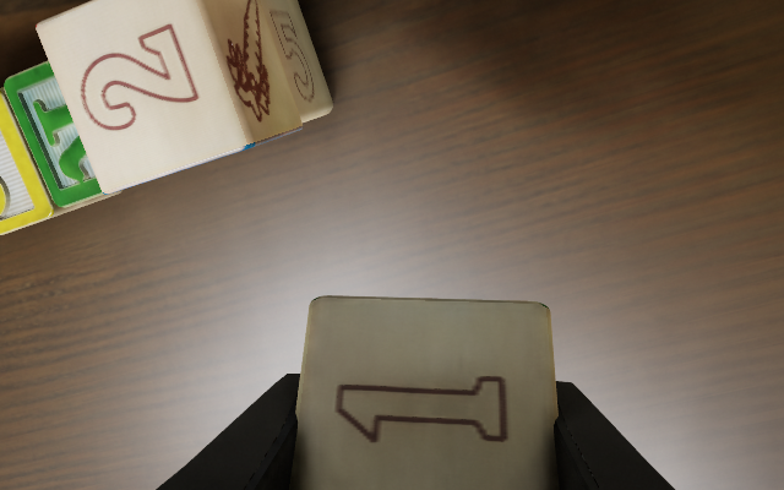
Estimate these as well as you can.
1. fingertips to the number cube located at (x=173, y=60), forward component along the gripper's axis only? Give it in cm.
roughly 3.9 cm
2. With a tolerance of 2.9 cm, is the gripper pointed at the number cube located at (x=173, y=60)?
no
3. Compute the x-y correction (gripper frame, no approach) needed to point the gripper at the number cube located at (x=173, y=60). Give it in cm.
4.2 cm left; 3.7 cm up
